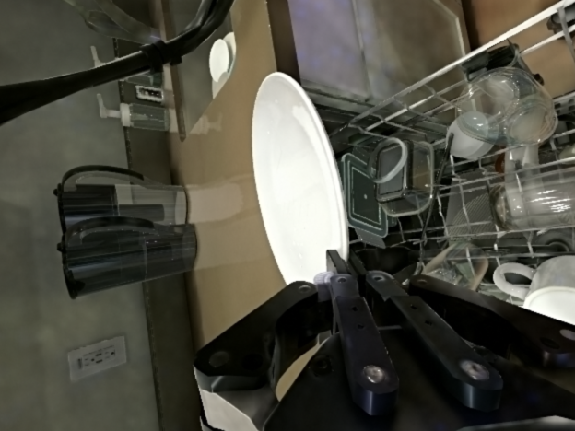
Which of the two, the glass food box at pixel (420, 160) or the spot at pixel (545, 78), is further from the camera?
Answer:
the spot at pixel (545, 78)
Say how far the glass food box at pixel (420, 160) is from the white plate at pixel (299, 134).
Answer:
36.1 centimeters
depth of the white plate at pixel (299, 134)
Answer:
20.1 centimeters
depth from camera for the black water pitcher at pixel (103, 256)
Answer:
56.9 centimeters
